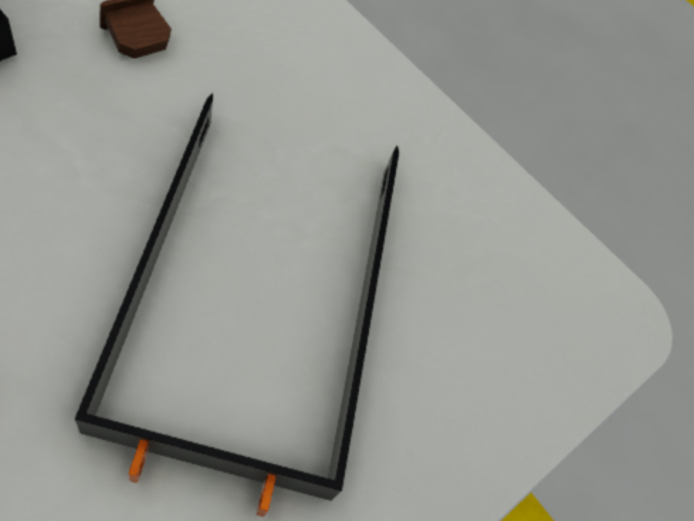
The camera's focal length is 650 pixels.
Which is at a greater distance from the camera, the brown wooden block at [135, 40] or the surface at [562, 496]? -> The surface at [562, 496].
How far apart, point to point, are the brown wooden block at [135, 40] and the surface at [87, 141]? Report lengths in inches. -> 3.4 in.
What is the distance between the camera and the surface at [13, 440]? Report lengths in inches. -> 11.4 in.
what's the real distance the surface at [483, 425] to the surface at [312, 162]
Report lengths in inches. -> 7.6 in.
